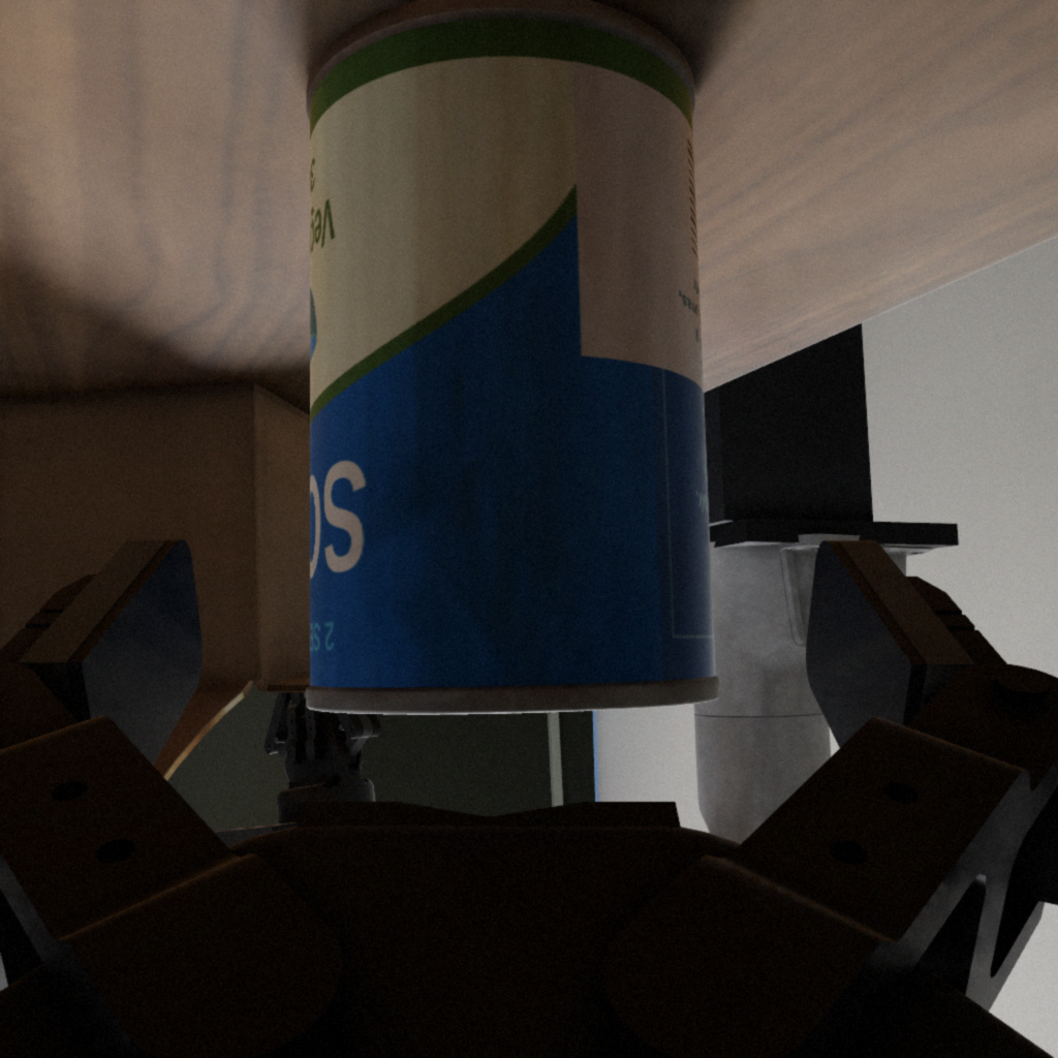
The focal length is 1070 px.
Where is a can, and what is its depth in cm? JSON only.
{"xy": [470, 395], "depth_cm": 14.7}
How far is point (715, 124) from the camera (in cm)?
19.5
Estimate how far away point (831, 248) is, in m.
0.26
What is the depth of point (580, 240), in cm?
15.2
